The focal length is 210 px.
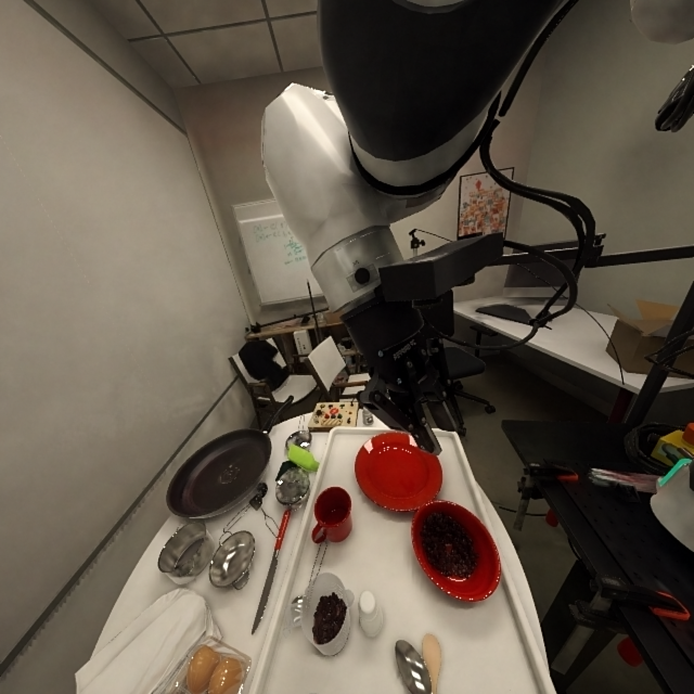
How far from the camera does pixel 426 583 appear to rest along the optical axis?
1.395 feet

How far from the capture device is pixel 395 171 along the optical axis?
0.480 ft

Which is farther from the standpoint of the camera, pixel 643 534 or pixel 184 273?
pixel 184 273

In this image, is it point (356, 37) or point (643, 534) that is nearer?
point (356, 37)

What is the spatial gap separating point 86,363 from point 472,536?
52.84 inches

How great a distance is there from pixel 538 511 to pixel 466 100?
1.69 meters

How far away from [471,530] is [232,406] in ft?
5.61

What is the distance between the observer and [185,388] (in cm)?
124.0

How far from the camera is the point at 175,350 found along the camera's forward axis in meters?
1.21

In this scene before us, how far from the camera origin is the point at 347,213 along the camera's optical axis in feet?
0.58

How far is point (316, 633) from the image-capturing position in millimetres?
374

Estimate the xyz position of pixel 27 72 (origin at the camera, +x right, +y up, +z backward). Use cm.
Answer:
(-113.9, 98.0, -75.2)

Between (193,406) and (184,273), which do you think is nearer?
(193,406)

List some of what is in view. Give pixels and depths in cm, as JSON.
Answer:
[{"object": "red bowl", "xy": [490, 570], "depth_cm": 40.5}, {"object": "office chair", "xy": [455, 368], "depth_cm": 157.8}, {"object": "red plate", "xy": [410, 473], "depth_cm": 63.4}, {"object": "small metal bowl", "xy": [221, 567], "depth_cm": 48.9}, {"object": "large dark frying pan", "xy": [194, 482], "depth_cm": 71.6}]

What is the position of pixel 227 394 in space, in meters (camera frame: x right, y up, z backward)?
(-0.934, -0.368, -1.645)

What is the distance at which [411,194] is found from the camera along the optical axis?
171 mm

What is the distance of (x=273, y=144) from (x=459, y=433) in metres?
1.85

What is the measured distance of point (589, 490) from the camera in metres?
0.47
